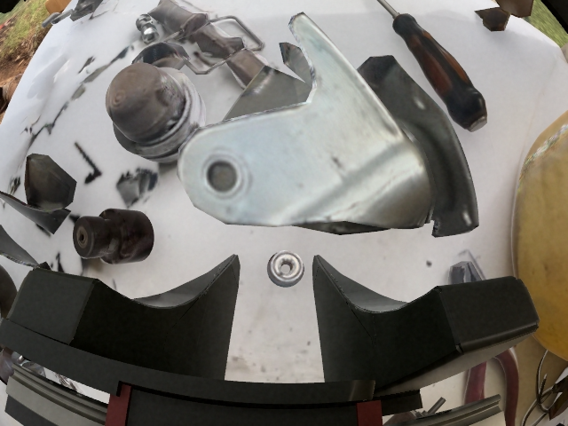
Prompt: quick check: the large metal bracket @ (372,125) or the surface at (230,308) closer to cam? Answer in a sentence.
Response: In the depth comparison of the large metal bracket @ (372,125) and the surface at (230,308), the closer one is the large metal bracket @ (372,125).

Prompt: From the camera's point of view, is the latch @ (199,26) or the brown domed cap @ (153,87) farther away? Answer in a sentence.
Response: Of the brown domed cap @ (153,87) and the latch @ (199,26), the one with the larger depth is the latch.

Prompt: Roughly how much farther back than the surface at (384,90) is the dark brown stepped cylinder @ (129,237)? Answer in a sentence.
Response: The difference in camera distance, the dark brown stepped cylinder @ (129,237) minus the surface at (384,90), is 24 millimeters.

